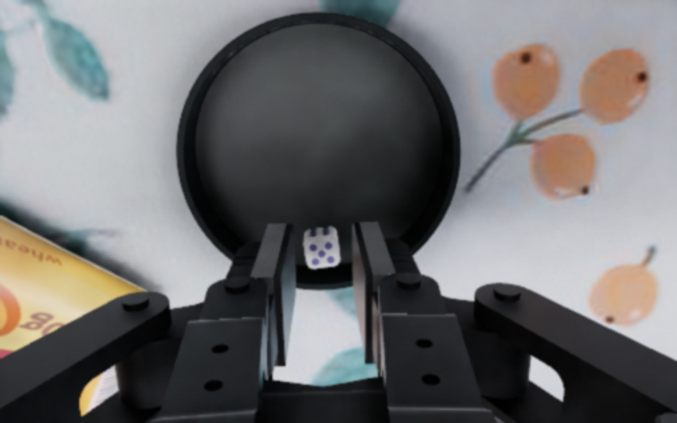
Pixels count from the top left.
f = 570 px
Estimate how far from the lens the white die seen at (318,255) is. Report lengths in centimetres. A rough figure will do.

18 centimetres or so.

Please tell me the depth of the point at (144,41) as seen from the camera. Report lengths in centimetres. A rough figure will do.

The point at (144,41) sits about 17 centimetres away.

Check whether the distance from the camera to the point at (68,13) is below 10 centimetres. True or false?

false

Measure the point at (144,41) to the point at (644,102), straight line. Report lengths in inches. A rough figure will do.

Roughly 6 inches in a straight line.

